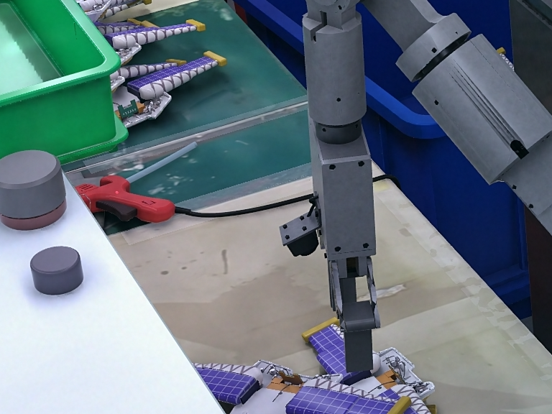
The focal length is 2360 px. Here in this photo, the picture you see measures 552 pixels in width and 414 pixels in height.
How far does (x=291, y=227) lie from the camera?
6.402ft

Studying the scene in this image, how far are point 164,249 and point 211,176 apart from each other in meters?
0.154

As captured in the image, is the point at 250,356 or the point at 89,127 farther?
the point at 250,356

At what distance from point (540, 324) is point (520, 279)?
60.7cm

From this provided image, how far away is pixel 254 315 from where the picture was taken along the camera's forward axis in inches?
96.30

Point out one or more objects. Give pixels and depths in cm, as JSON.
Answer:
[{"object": "red glue gun", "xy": [122, 205], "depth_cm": 261.9}, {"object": "black glue gun cord", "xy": [269, 207], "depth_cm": 261.8}, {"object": "dark grey cylinder", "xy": [59, 272], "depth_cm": 184.2}]

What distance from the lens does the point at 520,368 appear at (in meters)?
2.313

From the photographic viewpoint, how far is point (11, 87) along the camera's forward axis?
2.151 m

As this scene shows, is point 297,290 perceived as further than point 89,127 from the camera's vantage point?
Yes

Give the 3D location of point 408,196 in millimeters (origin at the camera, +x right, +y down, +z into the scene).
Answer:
(180, -14, 3197)

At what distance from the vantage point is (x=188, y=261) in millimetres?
2548

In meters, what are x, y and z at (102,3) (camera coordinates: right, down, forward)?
(-0.213, -0.251, 2.897)

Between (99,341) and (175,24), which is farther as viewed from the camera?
(175,24)

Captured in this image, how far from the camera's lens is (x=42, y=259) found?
6.098 ft

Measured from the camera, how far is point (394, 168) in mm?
3202

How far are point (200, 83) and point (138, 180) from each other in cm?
22.8

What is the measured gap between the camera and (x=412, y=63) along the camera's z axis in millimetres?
1816
